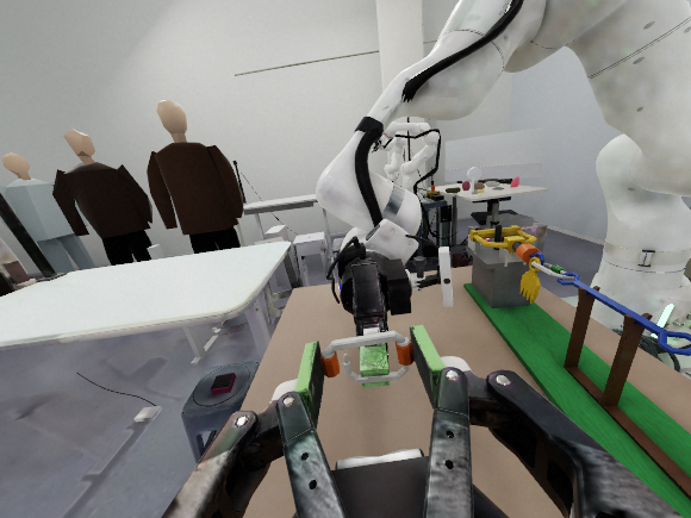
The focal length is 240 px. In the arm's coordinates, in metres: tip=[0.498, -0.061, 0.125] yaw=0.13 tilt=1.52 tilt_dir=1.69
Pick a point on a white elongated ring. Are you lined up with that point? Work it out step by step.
White elongated ring: at (381, 379)
Spot straight below the gripper: (389, 515)
Error right in the image ≈ 0.009 m (measured in the arm's xy plane; from this camera angle, the point appears left of the landing spot)
Error up in the image ≈ 0.019 m
Image right, in the arm's axes = (cos(yaw), sin(yaw)) = (cos(0.13), sin(0.13)) = (0.992, 0.130)
Image up, in the arm's axes = (-sin(yaw), cos(yaw)) = (-0.130, 0.992)
Move = error right · image right + error up · image up = 0.009 · (0.992, 0.130) + 0.019 · (-0.130, 0.992) = (0.006, 0.020) m
New position = tip + move = (0.498, -0.061) + (0.006, 0.020) = (0.504, -0.041) m
Length of the move = √(0.006² + 0.020²) = 0.021 m
Lined up (within 0.02 m)? 0.021 ≥ 0.02, so no
